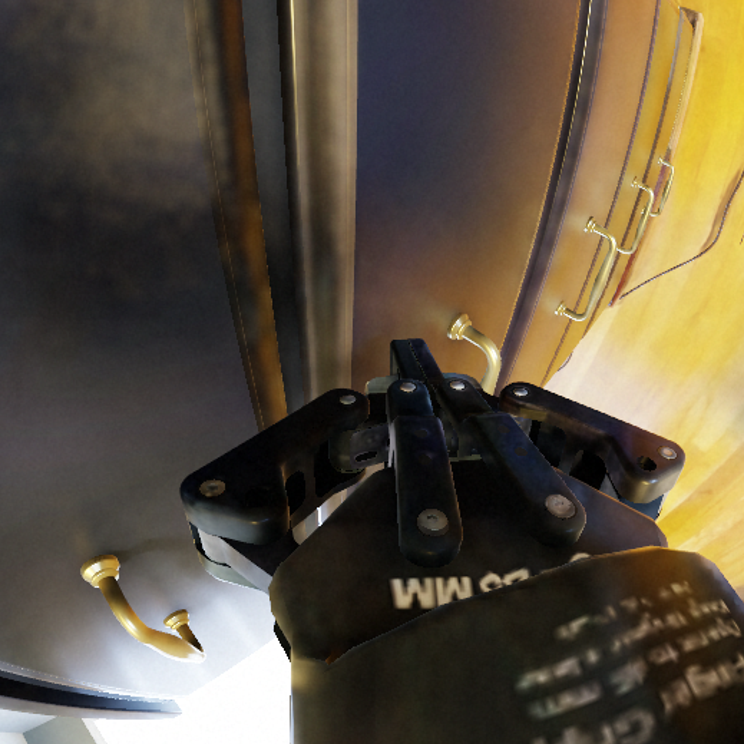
lateral delta fingertips to the surface at <591, 109>
Give it in metres.
=> right 0.14m
How far are the pincers' tips from the surface at <412, 257> in metres?
=> 0.04m
As viewed from the wrist camera, by how much is the surface at <591, 109> above or below the gripper's line in metres?
=> up 0.13m
